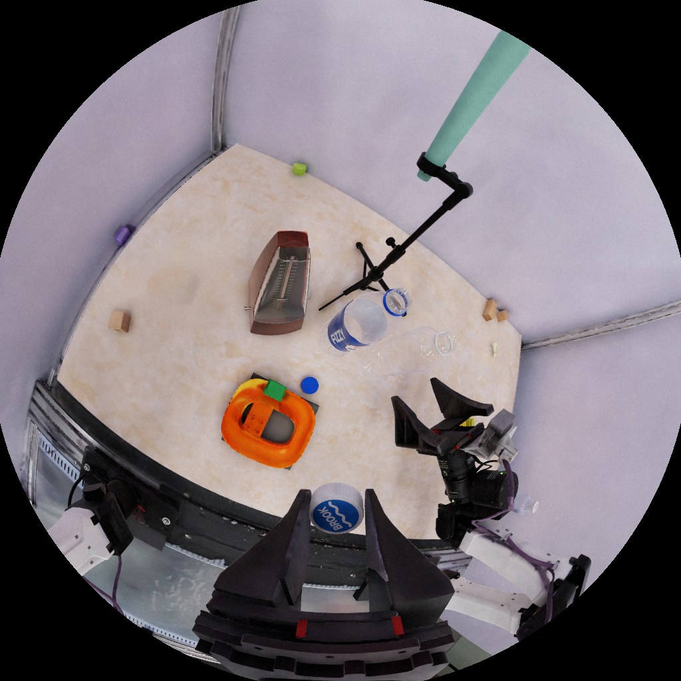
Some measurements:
the clear bottle at <384, 308> side relative to gripper (left/right): right
shift to point the fingers at the green rod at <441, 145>: right by 112 mm, up by 311 mm
tool tip to the brown metronome at <288, 240>: 240 mm
vertical end effector jog to the clear bottle at <384, 308> in wrist frame: up by 137 mm
camera-to-clear bottle at <384, 308> distance: 249 mm
